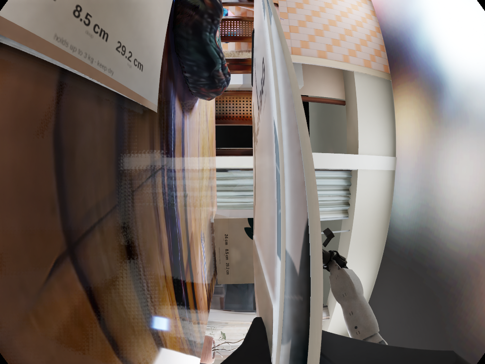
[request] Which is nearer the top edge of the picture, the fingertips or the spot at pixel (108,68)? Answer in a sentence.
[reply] The spot at pixel (108,68) is closer to the top edge than the fingertips.
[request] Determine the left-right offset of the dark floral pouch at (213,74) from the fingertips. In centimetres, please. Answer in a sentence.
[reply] In the left-right direction, the dark floral pouch at (213,74) is displaced from the claw by 6.0 cm to the left.
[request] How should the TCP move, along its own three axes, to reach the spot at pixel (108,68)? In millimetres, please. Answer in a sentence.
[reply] Using the gripper's own axes, the move from the fingertips to the spot at pixel (108,68) is 104 mm to the left, 144 mm up and 22 mm forward.
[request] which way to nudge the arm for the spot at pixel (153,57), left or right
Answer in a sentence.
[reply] For alignment with the spot at pixel (153,57), the direction of travel is left.
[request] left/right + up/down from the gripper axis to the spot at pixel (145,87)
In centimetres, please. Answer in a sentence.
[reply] The alignment correction needed for the spot at pixel (145,87) in gripper coordinates is 10.3 cm to the left and 15.6 cm up.
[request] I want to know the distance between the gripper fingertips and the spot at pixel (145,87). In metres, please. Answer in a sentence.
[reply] The distance from the fingertips to the spot at pixel (145,87) is 0.204 m.
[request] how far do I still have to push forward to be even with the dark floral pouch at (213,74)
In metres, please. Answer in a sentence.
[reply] The forward distance from the fingertips along the approach axis to the dark floral pouch at (213,74) is 0.217 m.
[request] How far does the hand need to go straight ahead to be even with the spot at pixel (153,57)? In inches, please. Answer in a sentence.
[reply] The fingertips would draw level with the spot at pixel (153,57) after a forward move of 3.4 in.
